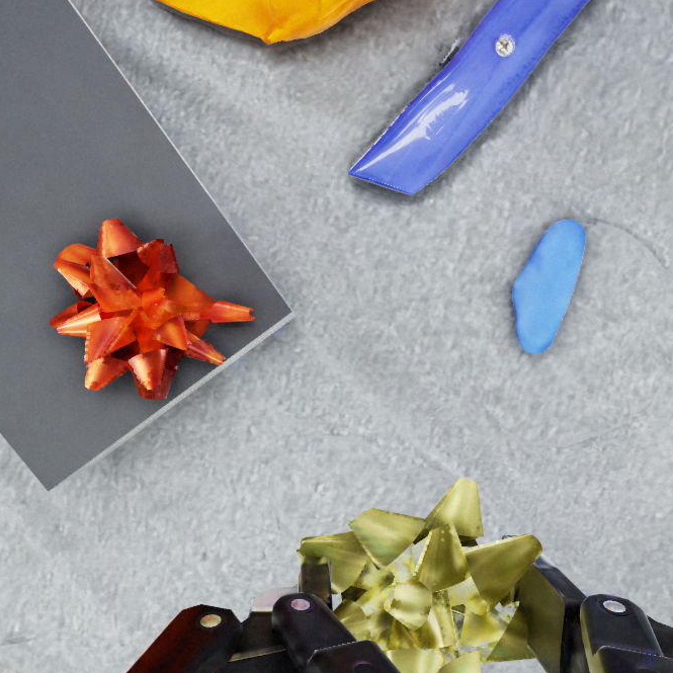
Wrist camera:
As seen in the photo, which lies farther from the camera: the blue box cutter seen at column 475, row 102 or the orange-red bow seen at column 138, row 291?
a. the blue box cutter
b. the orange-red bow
a.
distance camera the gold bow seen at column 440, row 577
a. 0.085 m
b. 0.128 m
b.
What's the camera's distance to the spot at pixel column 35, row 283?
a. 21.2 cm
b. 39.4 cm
a.
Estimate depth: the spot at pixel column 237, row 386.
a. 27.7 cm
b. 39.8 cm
a.
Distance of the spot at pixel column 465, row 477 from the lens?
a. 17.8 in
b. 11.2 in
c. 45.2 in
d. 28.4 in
b.
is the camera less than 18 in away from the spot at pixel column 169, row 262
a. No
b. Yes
b.
